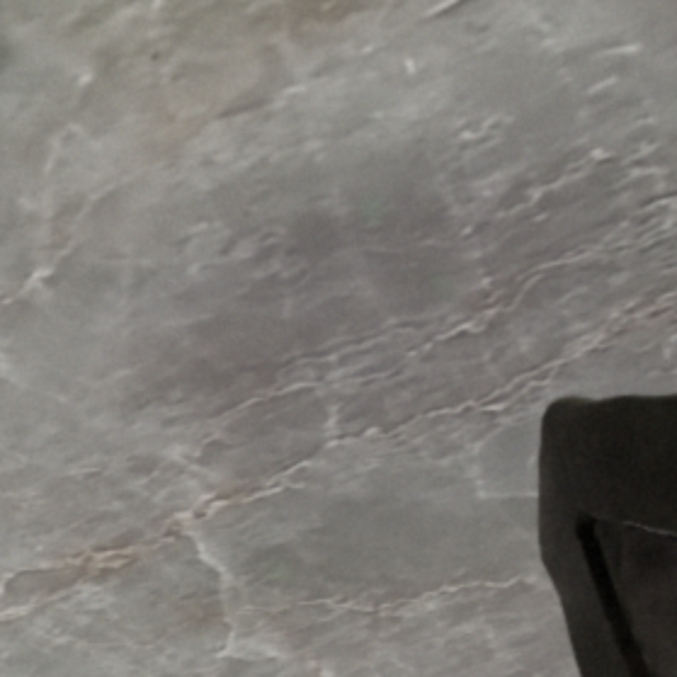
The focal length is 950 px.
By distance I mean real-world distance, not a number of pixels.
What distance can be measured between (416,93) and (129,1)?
43mm

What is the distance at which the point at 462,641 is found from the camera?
0.725 ft

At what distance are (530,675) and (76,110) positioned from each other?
0.17m

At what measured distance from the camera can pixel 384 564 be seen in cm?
20.0

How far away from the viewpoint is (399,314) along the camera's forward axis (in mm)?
161

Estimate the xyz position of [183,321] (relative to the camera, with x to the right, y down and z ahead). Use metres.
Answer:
(-0.025, -0.003, 0.152)

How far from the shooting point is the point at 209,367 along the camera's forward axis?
0.523 feet

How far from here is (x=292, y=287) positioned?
6.02 inches

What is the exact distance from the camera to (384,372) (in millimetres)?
168

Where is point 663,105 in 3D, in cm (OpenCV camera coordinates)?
(4.8, -3.5, 14.8)

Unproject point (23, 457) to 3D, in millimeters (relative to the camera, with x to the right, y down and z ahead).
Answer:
(-55, 21, 162)

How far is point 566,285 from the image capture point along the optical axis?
0.17 m

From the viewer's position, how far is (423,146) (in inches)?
5.61

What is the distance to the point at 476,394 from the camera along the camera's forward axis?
0.18m

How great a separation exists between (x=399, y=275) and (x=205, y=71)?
4.8 cm
